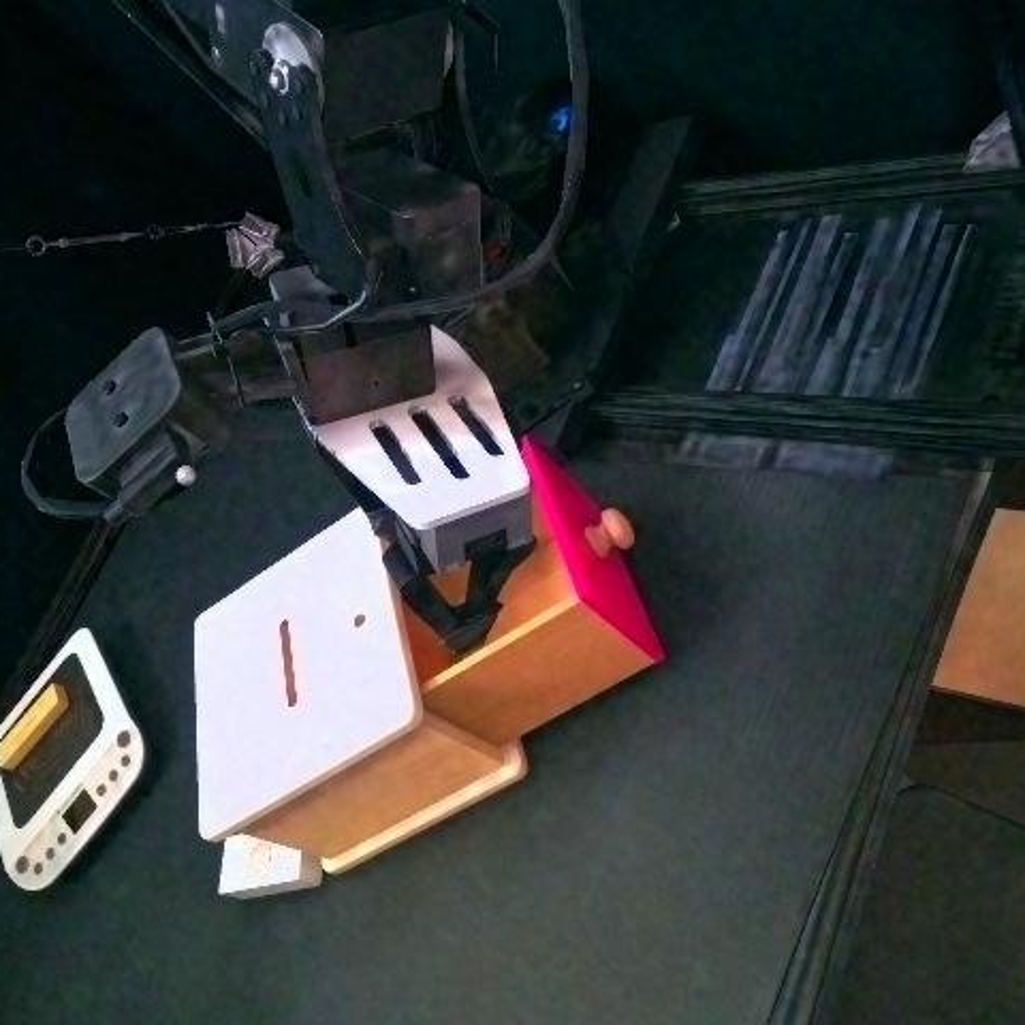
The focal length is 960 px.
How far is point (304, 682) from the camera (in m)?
0.525
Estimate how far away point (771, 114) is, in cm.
66.4
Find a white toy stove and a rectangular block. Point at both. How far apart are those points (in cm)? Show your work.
White toy stove: at (97, 776), depth ≈ 73.2 cm
Rectangular block: at (16, 744), depth ≈ 79.1 cm
Difference in the image plane ≈ 9.0 cm
Depth difference = 79.1 - 73.2 = 5.9 cm
Total distance = √(difference in the image plane² + depth difference²) = √(9.0² + 5.9²) = 10.8 cm
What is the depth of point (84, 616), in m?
0.913
